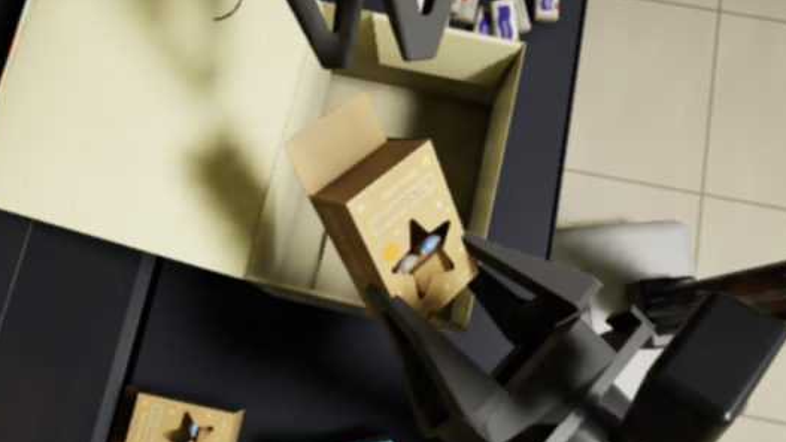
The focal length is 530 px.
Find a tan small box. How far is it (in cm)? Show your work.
Pixel: (361, 175)
Endpoints: (336, 107), (442, 307)
Size in pixels = √((442 - 336)² + (307 - 107)²) = 226 px
Physical size ≈ 10.5 cm
Distance from the camera = focal length × physical size / size in pixels = 530 × 10.5 / 226 = 24.6 cm
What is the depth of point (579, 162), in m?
1.557
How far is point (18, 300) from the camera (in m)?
0.307
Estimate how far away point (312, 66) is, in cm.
40.0
